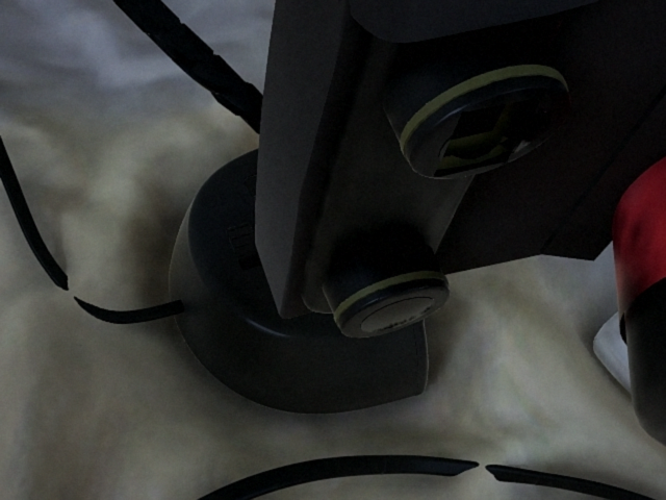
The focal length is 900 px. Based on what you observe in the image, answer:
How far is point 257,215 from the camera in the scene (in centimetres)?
18.6

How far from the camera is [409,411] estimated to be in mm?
286

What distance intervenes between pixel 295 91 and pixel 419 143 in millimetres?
29

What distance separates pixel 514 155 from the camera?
0.122 m

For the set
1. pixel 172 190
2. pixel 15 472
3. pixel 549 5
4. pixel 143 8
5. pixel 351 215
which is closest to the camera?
pixel 549 5

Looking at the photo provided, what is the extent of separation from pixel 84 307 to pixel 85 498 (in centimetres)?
6.8

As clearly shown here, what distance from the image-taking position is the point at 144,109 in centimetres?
36.1

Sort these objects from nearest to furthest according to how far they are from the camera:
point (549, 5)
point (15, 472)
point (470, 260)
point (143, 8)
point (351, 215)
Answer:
1. point (549, 5)
2. point (351, 215)
3. point (470, 260)
4. point (143, 8)
5. point (15, 472)

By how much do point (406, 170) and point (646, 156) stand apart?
0.129 feet

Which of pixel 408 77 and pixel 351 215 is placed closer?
pixel 408 77

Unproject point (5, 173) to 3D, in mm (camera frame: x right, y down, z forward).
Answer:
(-106, -25, 290)

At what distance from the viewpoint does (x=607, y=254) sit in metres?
0.321

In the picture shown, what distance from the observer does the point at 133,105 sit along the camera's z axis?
0.365m

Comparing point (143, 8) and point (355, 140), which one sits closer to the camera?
point (355, 140)

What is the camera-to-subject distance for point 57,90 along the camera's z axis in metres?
0.378

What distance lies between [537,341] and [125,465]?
130 millimetres

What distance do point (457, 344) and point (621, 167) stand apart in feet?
0.495

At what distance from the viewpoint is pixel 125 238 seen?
0.296m

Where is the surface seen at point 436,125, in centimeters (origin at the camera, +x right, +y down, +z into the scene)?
(1.2, -1.5, 10.8)

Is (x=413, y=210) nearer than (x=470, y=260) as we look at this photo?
Yes

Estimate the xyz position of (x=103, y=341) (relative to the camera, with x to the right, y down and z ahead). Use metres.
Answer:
(-0.071, 0.028, 0.277)

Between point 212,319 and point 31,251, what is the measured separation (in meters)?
0.070

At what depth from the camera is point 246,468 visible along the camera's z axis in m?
0.254
